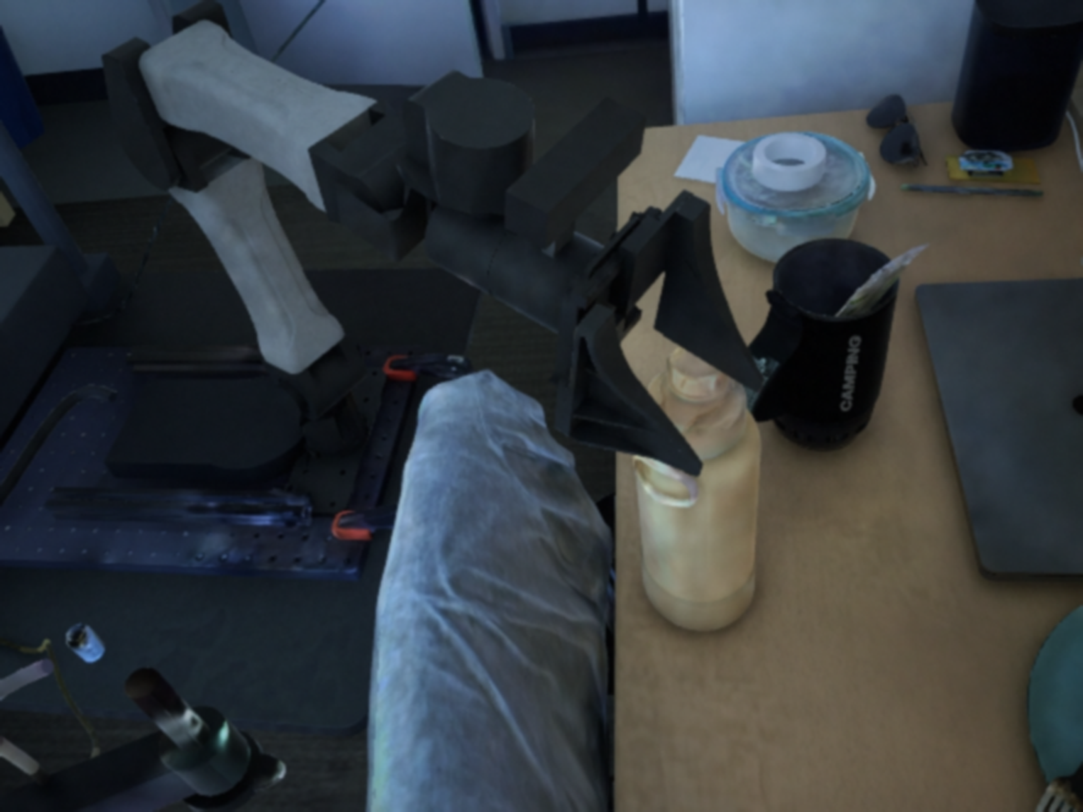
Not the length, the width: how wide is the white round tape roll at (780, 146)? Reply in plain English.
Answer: About 7.4 cm across.
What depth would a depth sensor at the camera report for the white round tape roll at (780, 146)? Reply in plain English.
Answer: About 107.2 cm from the camera.
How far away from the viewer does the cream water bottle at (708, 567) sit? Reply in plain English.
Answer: Approximately 72.8 cm.
